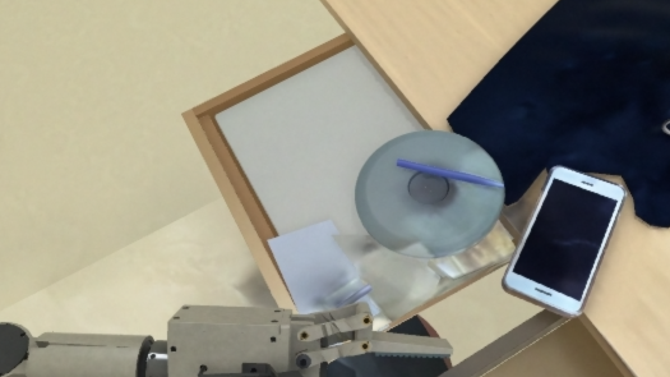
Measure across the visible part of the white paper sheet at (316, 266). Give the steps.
Actual size ≈ 7.8 cm
Edge pixels: (284, 281), (345, 254)
Apparent size = √((345 − 284)² + (281 − 254)²) = 67 px
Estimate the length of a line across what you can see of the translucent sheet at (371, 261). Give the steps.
Actual size ≈ 12.4 cm
Edge pixels: (341, 235), (421, 303)
Apparent size = √((421 − 341)² + (303 − 235)²) = 105 px
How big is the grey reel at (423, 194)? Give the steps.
Actual size ≈ 16.9 cm
Edge pixels: (354, 194), (505, 194)
Apparent size = 505 − 354 = 151 px
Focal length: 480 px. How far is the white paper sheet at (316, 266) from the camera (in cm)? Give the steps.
Depth = focal length × actual size / apparent size = 480 × 7.8 / 67 = 55.9 cm
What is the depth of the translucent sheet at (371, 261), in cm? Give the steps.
Depth = focal length × actual size / apparent size = 480 × 12.4 / 105 = 56.7 cm
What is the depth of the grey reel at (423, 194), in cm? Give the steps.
Depth = focal length × actual size / apparent size = 480 × 16.9 / 151 = 53.7 cm
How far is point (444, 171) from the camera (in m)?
0.550
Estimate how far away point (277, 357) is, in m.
0.325
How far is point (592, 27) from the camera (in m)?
0.606
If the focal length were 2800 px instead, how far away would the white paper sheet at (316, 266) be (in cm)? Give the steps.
Depth = focal length × actual size / apparent size = 2800 × 7.8 / 67 = 326.0 cm
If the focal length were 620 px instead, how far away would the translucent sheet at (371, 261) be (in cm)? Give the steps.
Depth = focal length × actual size / apparent size = 620 × 12.4 / 105 = 73.2 cm
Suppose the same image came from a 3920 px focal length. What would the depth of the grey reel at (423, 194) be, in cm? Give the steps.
Depth = focal length × actual size / apparent size = 3920 × 16.9 / 151 = 438.7 cm
